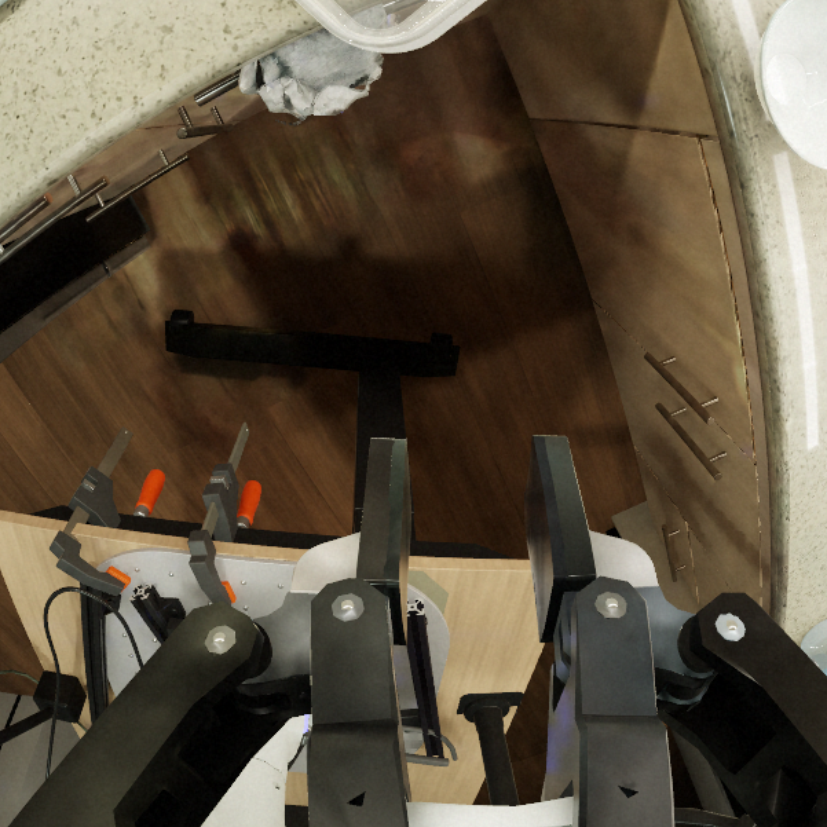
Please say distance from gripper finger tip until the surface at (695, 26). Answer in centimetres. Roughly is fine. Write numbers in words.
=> Thirty-nine centimetres.
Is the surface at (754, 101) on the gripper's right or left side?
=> Right.
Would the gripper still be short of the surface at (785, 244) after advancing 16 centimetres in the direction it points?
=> Yes.
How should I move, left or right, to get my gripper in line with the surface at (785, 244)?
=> Right.
